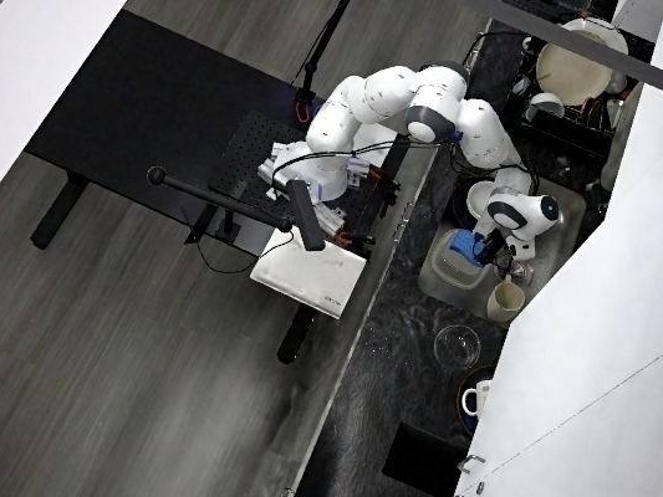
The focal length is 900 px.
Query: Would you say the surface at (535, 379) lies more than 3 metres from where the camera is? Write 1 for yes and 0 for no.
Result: 0
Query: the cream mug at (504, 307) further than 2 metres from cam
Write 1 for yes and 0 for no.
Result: 1
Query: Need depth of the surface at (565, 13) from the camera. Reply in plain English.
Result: Maybe 2.82 metres.
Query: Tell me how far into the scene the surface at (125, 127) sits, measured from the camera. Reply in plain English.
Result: Maybe 2.73 metres.
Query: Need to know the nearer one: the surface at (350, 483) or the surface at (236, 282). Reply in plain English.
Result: The surface at (350, 483), I think.
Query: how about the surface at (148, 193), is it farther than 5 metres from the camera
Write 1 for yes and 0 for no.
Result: 0
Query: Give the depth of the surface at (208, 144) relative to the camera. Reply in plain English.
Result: Depth: 2.75 metres.
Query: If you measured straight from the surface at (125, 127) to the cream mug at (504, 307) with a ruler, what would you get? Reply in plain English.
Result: Roughly 1.26 metres.
